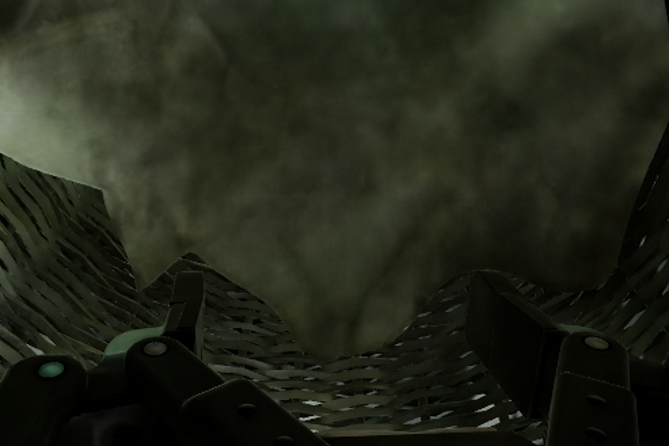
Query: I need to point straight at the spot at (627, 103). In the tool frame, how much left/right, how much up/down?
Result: 0.083m to the right and 0.052m up
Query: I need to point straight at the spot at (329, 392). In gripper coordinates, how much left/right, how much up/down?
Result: 0.010m to the right and 0.068m down
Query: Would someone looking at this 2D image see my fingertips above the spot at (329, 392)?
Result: Yes
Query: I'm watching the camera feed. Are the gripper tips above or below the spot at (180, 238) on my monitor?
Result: Below
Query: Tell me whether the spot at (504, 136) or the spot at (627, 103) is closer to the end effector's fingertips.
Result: The spot at (504, 136)
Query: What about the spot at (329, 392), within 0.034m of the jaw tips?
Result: No
